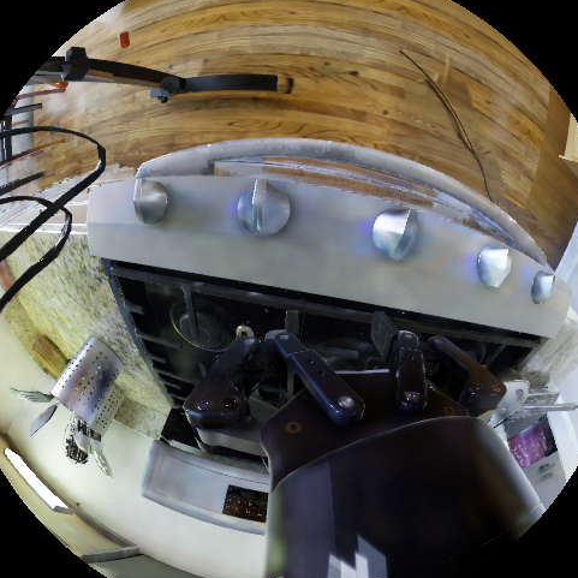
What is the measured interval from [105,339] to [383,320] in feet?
1.791

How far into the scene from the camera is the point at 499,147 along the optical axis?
2.220 feet

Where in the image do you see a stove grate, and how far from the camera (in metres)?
(347, 314), 0.226 metres

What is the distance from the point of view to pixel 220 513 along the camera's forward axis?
33.0cm

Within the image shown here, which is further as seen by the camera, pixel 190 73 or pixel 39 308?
pixel 190 73

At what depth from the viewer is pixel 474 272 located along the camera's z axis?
0.631ft

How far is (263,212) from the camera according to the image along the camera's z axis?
0.583 ft

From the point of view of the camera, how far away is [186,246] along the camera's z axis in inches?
8.52

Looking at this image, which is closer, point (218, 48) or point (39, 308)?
point (39, 308)

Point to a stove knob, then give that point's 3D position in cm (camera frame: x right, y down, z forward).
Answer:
(399,243), at (9.2, -3.8, 17.6)

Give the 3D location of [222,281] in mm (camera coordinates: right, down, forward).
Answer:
(-83, -9, 283)

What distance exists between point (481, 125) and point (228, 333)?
1.386 meters

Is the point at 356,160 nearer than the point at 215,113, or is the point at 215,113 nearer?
the point at 356,160

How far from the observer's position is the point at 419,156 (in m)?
0.840

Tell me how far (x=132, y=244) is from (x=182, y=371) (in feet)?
1.067

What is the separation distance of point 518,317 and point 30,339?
4.650ft

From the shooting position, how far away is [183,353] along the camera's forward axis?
0.398 meters

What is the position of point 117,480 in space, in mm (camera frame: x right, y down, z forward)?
(-536, 589, 398)

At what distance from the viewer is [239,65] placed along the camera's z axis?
0.690 metres
